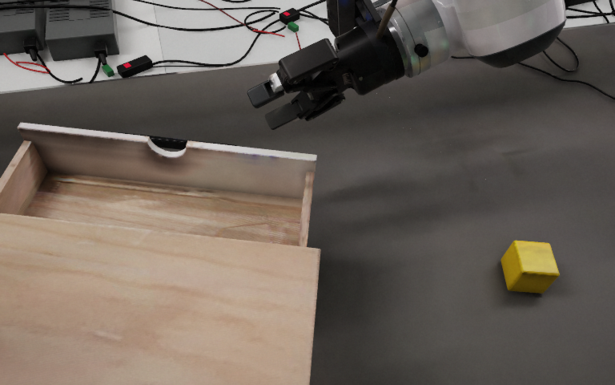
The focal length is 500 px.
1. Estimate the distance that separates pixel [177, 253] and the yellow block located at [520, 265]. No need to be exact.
44 centimetres.
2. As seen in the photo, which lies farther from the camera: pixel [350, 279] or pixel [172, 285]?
Pixel [350, 279].
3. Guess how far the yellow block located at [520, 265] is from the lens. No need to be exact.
63 centimetres.
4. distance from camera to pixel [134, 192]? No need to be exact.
57 centimetres.
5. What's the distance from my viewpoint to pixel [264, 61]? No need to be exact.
96 centimetres.
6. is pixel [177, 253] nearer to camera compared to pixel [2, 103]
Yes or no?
Yes.
